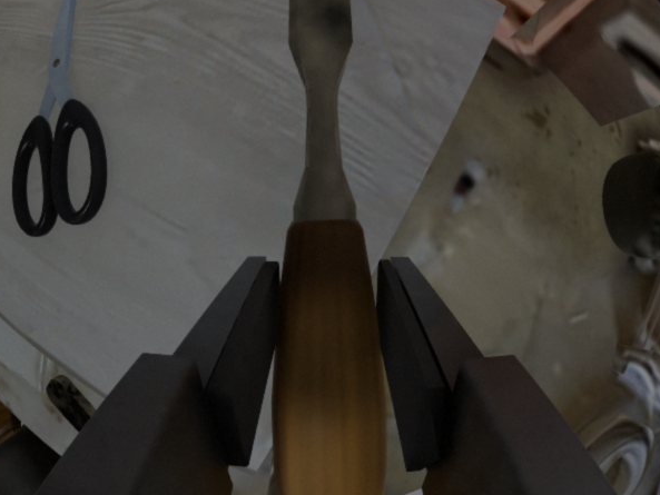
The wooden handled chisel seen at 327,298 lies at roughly 6.3 centimetres from the camera.
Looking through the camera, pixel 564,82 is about 22.2 centimetres away.
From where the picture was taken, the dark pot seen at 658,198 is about 17.7 centimetres away.
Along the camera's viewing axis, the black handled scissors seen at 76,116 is 14.1 centimetres out.
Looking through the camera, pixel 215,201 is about 15.7 centimetres away.
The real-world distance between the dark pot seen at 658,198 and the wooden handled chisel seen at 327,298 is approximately 28.1 centimetres.
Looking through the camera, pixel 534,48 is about 21.8 centimetres away.
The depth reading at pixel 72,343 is 16.2 centimetres.
